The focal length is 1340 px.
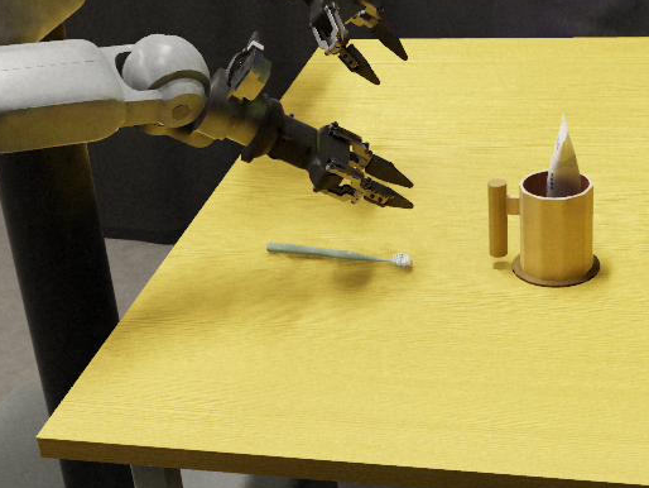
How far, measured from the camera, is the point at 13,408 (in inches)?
89.89

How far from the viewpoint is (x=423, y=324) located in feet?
4.862

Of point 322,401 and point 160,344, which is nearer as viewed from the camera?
point 322,401

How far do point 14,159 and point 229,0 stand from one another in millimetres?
1339

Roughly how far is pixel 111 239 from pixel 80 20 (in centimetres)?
58.6

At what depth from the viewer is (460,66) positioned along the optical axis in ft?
7.187

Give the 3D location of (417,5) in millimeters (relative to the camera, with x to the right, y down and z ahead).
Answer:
(195, -502, 2857)

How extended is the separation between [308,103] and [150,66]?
69.0 centimetres

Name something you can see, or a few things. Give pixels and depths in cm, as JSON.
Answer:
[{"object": "round brown coaster", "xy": [587, 276], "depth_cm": 153.8}, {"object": "white toothpaste tube", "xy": [561, 162], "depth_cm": 149.3}, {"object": "light green toothbrush", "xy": [287, 249], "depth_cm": 164.8}, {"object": "tan cup", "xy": [546, 228], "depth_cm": 150.7}]

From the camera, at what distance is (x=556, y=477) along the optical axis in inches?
48.11

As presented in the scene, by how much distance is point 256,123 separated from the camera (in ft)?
4.858

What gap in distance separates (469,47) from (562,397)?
1.050 metres

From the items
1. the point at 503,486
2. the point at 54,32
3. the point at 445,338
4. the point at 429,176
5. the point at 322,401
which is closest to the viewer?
the point at 503,486

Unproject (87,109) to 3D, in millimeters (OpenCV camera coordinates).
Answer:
(-244, -139, 1387)

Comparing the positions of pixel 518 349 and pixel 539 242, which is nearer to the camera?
pixel 518 349

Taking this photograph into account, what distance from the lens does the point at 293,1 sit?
117.51 inches

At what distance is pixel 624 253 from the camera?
1.586m

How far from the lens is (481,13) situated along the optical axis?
280.1 centimetres
